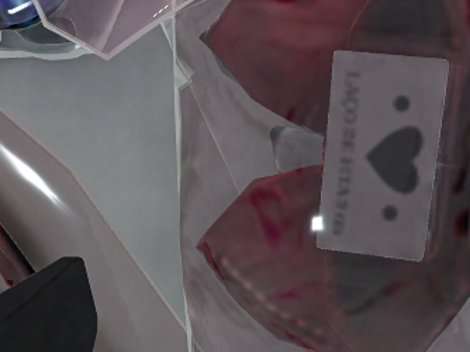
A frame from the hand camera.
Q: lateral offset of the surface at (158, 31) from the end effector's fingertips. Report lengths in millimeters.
left 45 millimeters

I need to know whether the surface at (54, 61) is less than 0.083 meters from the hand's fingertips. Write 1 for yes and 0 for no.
0

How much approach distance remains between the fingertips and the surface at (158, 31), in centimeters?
roughly 8.9 centimeters

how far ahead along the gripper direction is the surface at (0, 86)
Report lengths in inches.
roughly 3.2 inches

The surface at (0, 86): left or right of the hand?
left

